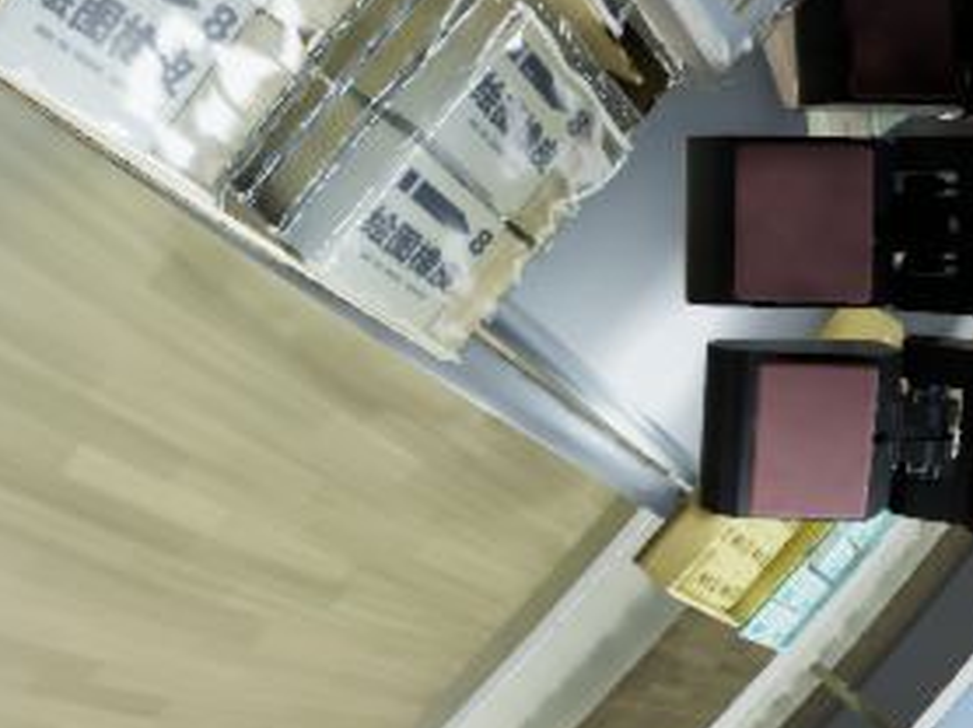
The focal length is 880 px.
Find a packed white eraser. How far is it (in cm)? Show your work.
Location: (463, 145)
Edges: (358, 303), (578, 35)
Size in the image = sqrt((578 - 358)^2 + (303 - 35)^2) = 347 px
Physical size: about 5.5 cm
Distance from the camera = focal length * physical size / size in the image = 880 * 5.5 / 347 = 13.9 cm
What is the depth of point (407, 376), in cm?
157.4
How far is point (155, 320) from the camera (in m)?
1.192
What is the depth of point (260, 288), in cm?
128.3
